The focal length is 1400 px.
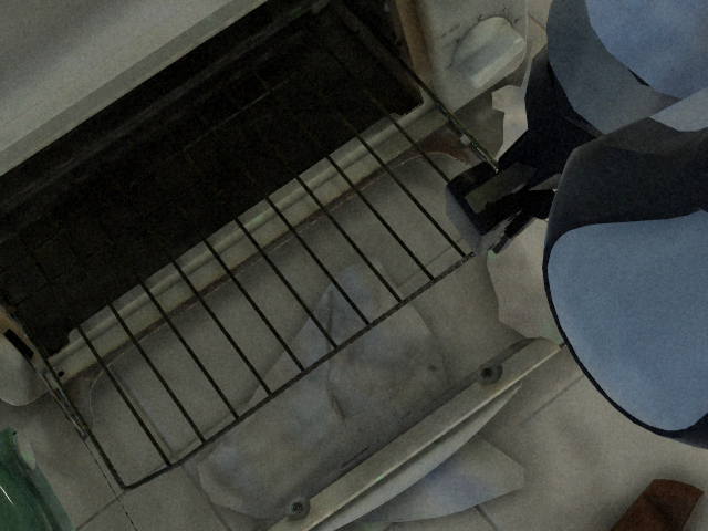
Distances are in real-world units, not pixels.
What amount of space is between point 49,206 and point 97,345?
0.097 metres

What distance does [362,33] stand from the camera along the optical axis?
2.781 ft

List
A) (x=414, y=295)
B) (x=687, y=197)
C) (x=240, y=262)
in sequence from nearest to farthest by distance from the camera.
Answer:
(x=687, y=197), (x=414, y=295), (x=240, y=262)

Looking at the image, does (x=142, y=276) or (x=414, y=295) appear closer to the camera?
(x=414, y=295)

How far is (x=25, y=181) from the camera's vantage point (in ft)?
2.699

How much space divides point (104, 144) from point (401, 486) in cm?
28.0

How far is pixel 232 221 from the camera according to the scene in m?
0.803

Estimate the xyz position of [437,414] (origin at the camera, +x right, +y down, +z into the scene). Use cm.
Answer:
(4.2, 7.6, 71.2)

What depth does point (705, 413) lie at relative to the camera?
373mm

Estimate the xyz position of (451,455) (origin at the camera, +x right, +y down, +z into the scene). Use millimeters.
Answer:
(52, 100, 740)

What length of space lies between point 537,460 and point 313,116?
9.89 inches

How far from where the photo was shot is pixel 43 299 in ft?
2.697

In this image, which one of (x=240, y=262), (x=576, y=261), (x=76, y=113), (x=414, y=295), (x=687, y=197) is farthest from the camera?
(x=240, y=262)

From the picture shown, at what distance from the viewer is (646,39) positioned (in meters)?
0.461

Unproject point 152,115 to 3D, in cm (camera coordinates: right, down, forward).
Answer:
(-12.2, -9.1, 84.9)

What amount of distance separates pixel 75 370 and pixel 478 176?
29.9cm

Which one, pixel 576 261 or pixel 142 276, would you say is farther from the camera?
pixel 142 276

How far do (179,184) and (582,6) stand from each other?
403mm

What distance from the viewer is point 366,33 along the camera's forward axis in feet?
2.747

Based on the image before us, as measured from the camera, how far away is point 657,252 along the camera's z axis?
35.6cm

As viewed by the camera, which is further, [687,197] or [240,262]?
[240,262]

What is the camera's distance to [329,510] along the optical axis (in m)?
0.698
